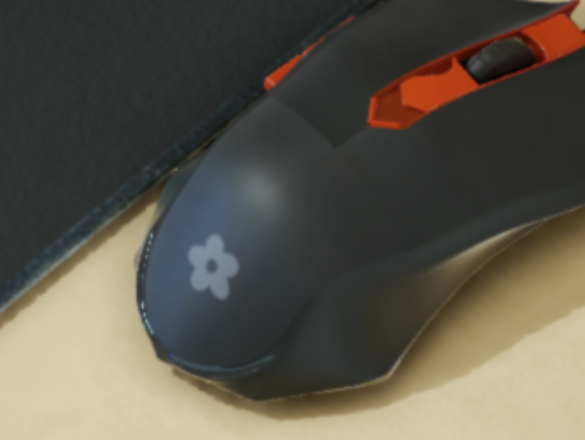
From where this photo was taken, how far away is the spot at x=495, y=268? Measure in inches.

40.5 in from the camera.

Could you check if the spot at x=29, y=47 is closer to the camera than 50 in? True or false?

true

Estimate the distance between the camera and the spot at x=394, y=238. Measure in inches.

Its depth is about 39.3 in.

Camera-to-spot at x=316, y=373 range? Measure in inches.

About 39.6 in.

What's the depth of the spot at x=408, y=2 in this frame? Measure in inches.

Depth: 41.0 in.

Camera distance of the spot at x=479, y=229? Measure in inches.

That's 39.5 in.

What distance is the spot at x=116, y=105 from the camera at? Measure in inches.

41.4 in from the camera.

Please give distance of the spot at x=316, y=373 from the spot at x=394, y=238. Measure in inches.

I get 1.4 in.

